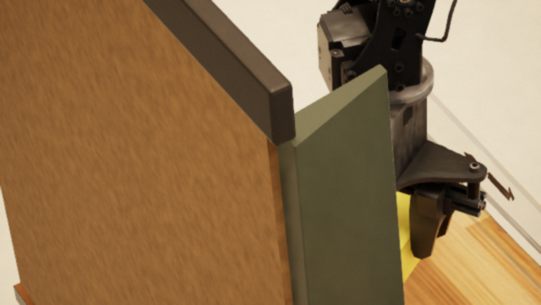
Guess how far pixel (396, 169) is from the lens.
39.8 inches.
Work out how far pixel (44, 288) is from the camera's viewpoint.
43.6 inches.
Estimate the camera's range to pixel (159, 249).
34.6 inches.
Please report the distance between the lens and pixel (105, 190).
36.2 inches.
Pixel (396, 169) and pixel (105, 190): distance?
6.5 inches.
